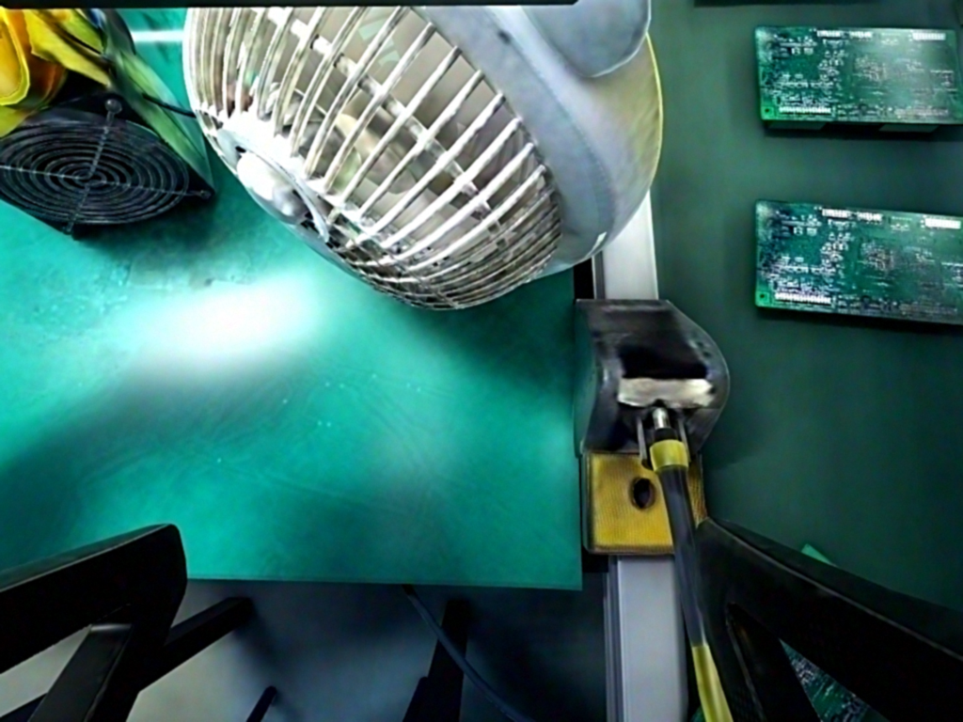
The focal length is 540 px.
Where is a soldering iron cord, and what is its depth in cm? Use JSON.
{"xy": [420, 607], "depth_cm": 42.5}
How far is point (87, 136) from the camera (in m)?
0.336
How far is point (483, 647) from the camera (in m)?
1.067
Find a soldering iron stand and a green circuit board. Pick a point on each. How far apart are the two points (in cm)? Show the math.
Soldering iron stand: at (627, 360), depth: about 33.4 cm
Green circuit board: at (790, 72), depth: about 44.0 cm
Offset across the image: about 28.4 cm
Depth offset = 44.0 - 33.4 = 10.6 cm
Distance = sqrt(offset across the image^2 + depth offset^2) = sqrt(28.4^2 + 10.6^2) = 30.3 cm
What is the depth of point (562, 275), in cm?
41.7
